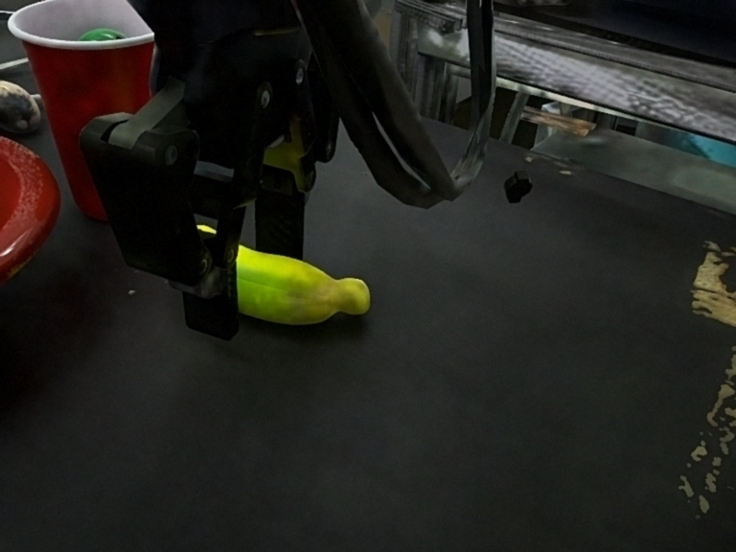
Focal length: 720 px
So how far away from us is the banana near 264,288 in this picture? 11.9 inches.
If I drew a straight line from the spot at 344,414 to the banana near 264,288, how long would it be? 2.5 inches.
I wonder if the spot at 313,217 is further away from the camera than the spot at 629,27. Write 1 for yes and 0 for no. 0
